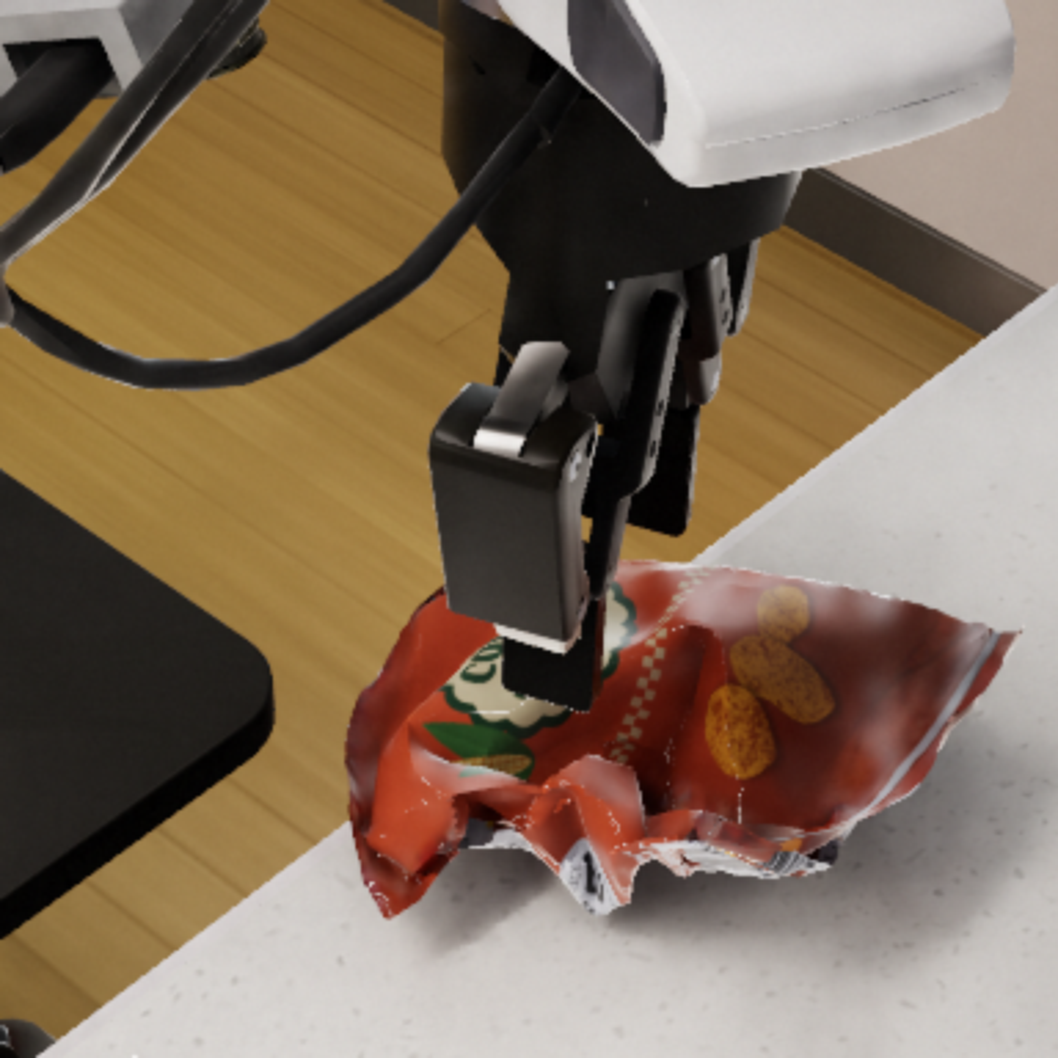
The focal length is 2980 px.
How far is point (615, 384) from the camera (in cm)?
59.8
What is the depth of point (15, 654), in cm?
81.6
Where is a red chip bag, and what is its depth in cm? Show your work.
Position in the image: (827, 717)
Opposite edges: (344, 741), (947, 733)
Apparent size = √((947 − 344)² + (741 − 733)²) = 603 px
Physical size ≈ 14.2 cm
Distance = focal length × physical size / apparent size = 2980 × 14.2 / 603 = 70.2 cm
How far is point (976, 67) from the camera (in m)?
0.500
